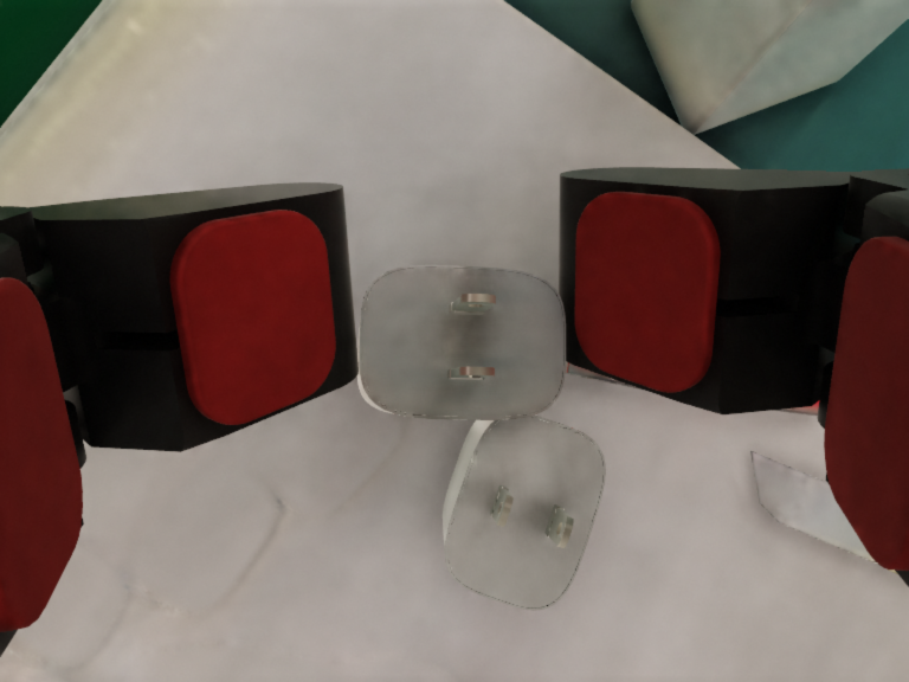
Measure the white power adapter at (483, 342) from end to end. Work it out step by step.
True size ≈ 4.1 cm
Edge pixels: (357, 342), (565, 342)
Apparent size = 565 - 357 = 208 px
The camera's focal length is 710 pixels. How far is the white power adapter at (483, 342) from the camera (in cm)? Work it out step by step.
Depth = focal length · true size / apparent size = 710 · 4.1 / 208 = 14.0 cm
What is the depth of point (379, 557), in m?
0.199
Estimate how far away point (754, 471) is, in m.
0.202
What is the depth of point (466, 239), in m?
0.208
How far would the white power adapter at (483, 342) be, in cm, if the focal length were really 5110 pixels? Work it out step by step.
Depth = focal length · true size / apparent size = 5110 · 4.1 / 208 = 100.7 cm
